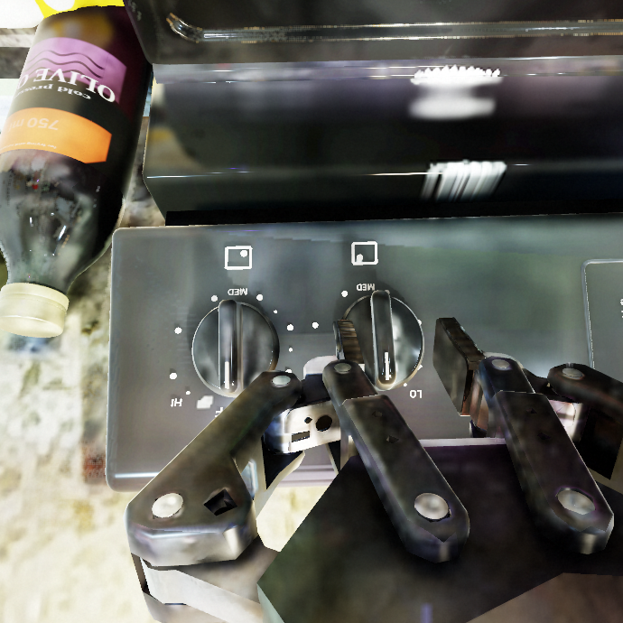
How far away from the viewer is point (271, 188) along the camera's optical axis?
30.0 centimetres

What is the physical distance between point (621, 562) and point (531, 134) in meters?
0.301

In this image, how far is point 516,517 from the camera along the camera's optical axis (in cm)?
7.6

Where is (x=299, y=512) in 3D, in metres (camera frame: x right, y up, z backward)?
(-0.008, -0.134, -0.281)

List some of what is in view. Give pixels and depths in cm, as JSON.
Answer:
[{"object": "olive oil bottle", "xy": [36, 189], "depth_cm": 24.2}, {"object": "stove knob", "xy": [240, 323], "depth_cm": 21.5}]

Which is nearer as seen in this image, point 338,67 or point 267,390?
point 267,390

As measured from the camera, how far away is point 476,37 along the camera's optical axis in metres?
0.294

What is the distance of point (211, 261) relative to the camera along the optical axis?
236 millimetres

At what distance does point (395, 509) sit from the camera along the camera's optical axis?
2.84 inches

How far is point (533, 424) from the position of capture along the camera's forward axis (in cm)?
9.1

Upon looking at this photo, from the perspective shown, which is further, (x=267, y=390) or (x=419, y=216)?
(x=419, y=216)

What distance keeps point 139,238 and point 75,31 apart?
16.8cm

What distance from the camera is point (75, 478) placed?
0.294 metres

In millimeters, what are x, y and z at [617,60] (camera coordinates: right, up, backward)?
(223, 183, -308)

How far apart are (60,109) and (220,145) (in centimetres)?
9.6

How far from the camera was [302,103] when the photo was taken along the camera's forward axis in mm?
309

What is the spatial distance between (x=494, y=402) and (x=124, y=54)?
338 mm

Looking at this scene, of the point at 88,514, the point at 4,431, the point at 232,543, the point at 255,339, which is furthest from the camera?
the point at 4,431
